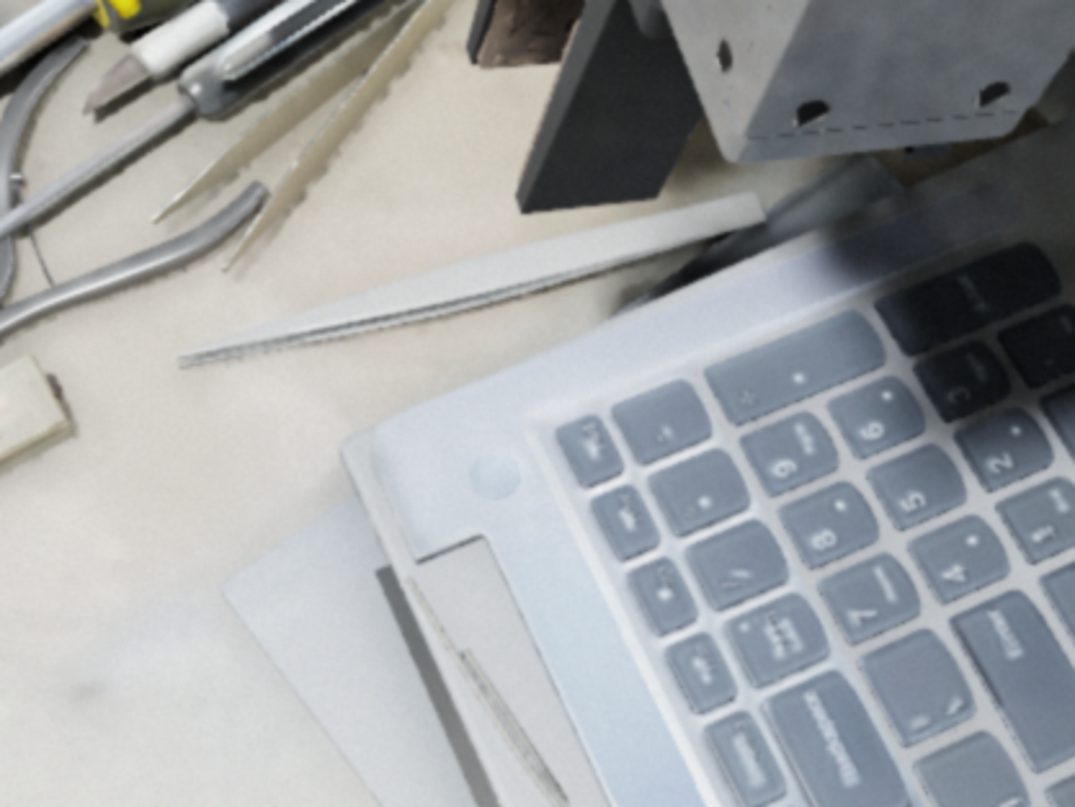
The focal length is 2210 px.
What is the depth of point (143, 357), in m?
0.434
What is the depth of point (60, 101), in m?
0.465
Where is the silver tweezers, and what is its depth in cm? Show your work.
Location: (483, 274)
Edge pixels: (175, 356), (762, 209)
Size in pixels = √((762 − 175)² + (356 − 209)²) = 605 px
Actual size ≈ 12.0 cm
Distance = focal length × actual size ÷ size in pixels = 2210 × 12.0 ÷ 605 = 43.8 cm
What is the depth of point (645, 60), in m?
0.353
